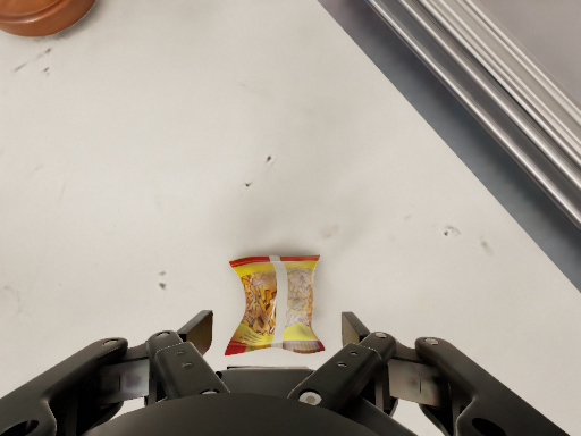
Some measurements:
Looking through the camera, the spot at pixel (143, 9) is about 24.9 centimeters away.
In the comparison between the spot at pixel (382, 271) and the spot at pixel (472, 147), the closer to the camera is the spot at pixel (382, 271).
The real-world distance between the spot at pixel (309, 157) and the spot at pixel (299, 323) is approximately 15.8 centimeters.
